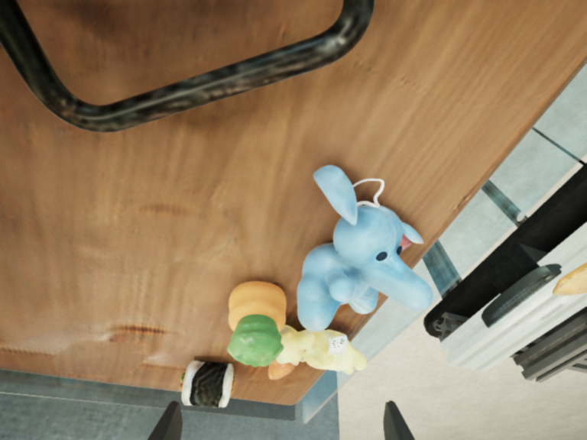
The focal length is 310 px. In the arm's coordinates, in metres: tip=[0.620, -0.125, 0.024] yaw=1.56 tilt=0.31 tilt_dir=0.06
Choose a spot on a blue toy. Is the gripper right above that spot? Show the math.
Blue toy: at (351, 256)
Spot straight below the gripper: (283, 250)
Error right in the image ≈ 0.033 m
Error up in the image ≈ 0.023 m
Image right, in the arm's axes = (cos(yaw), sin(yaw)) = (cos(1.56), sin(1.56)) = (0.011, 1.000)
Image up, in the arm's axes = (-sin(yaw), cos(yaw)) = (-1.000, 0.011)
Move = error right * image right + error up * image up = 0.033 * (0.011, 1.000) + 0.023 * (-1.000, 0.011) = (-0.023, 0.033) m
New position = tip + move = (0.620, -0.125) + (-0.023, 0.033) = (0.597, -0.092) m
Length of the move = sqrt((-0.023)^2 + 0.033^2) = 0.040 m
Lined up (within 0.02 m)? 0.040 >= 0.02, so no
